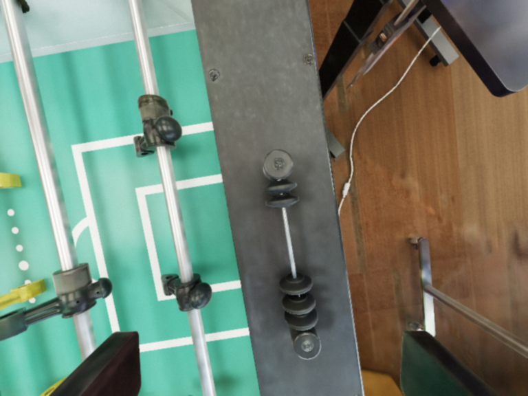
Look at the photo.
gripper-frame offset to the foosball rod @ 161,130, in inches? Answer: About 4.6 inches to the left, 4.6 inches up and 5.2 inches forward.
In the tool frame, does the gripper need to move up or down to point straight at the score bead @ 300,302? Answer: In the end effector's frame, pointing straight at the score bead @ 300,302 requires the gripper to move down.
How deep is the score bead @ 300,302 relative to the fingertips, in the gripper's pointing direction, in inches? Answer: Around 3.4 inches to go.
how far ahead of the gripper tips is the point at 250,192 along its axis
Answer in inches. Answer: The point at 250,192: 4.5 inches.
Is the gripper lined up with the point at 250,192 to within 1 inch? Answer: No
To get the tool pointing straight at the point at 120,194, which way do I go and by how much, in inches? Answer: It needs 9.9 inches to the left and 1.5 inches up.
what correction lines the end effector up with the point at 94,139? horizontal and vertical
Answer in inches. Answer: You'd go 11.4 inches to the left and 5.3 inches up.
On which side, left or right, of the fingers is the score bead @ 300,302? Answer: My answer: right.
